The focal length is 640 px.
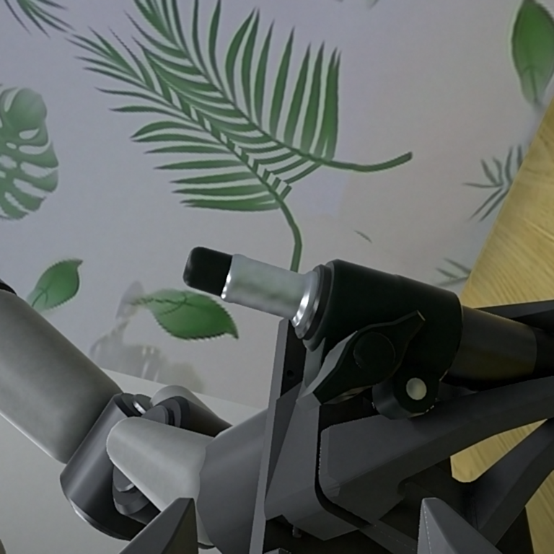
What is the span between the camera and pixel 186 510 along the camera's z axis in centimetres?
9.9

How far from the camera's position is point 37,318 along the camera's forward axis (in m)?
0.40

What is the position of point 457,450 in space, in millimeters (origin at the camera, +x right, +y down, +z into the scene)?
(49, 47, 175)

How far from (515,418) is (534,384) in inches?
0.41

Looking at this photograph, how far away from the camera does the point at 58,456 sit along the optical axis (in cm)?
35.5

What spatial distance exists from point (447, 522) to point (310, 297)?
0.264ft

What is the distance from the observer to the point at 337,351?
0.15 m

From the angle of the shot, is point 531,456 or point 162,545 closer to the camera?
point 162,545

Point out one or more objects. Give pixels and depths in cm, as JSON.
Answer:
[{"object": "black tripod stand", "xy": [335, 322], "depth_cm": 16.2}]

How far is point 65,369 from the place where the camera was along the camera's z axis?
1.197 ft

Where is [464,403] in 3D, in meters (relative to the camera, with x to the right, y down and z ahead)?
(0.051, 0.034, 0.175)

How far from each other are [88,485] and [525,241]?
0.50m

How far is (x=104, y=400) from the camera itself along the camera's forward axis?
1.176 feet

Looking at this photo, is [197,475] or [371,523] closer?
[371,523]

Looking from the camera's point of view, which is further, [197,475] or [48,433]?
[48,433]

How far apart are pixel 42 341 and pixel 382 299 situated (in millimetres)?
272

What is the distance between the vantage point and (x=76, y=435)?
0.35 m

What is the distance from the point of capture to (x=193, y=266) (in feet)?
0.54
